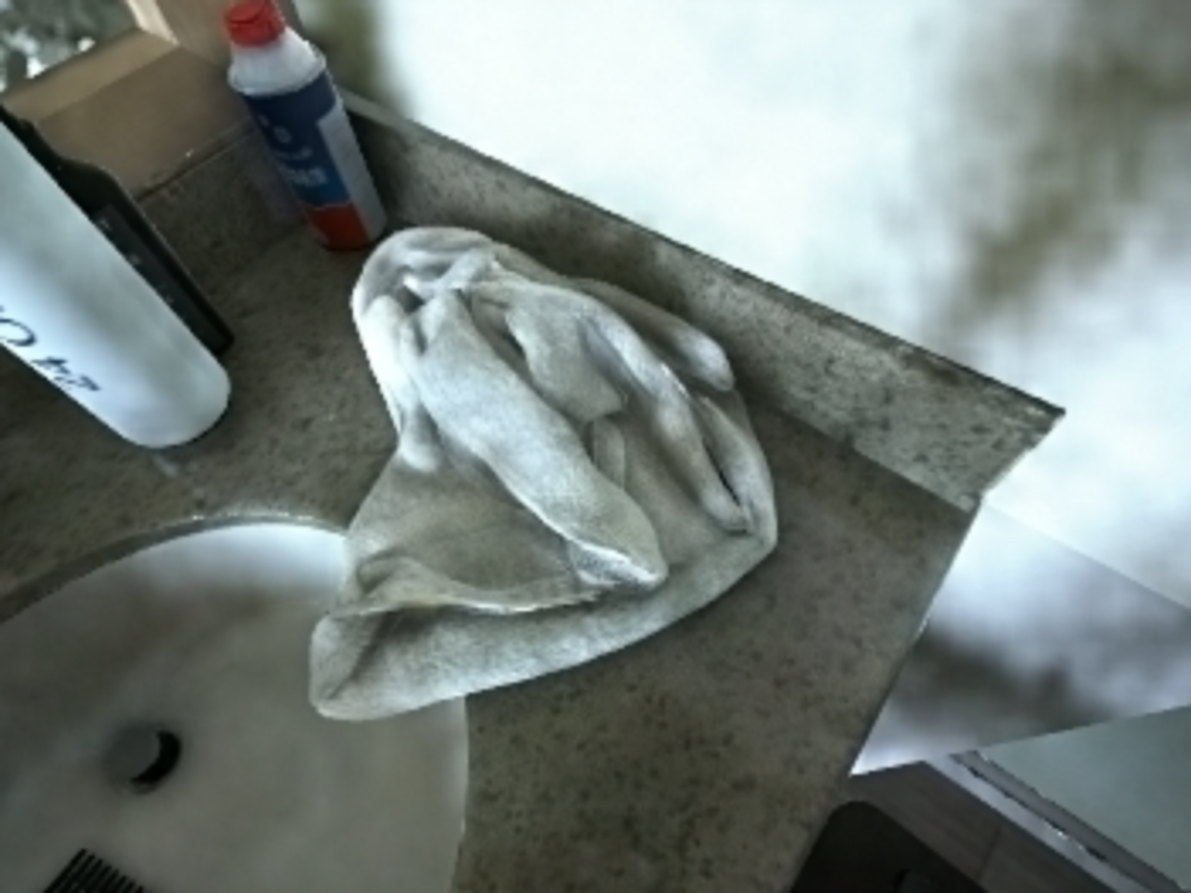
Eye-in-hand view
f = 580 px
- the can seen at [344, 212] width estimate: 59 millimeters.
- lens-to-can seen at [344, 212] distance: 446 millimeters.
